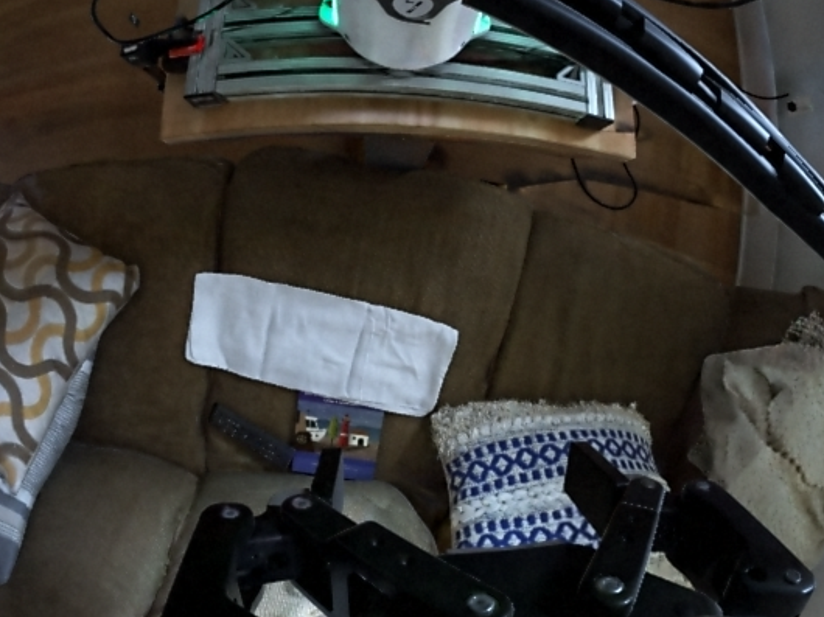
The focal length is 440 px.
Robot, how far up or down in your own frame do you need to shift to line up with pixel (x=439, y=41)?
(A) up: 0.306 m (B) down: 0.306 m
A

How do I reposition the tool tip sideways and up or down so it's aimed at pixel (x=392, y=72)?
(A) left: 0.012 m, then down: 0.299 m (B) left: 0.012 m, then up: 0.299 m
B

How far forward must the end effector still travel before its fingertips draw level with pixel (x=392, y=72)?
(A) 0.639 m (B) 0.321 m
B

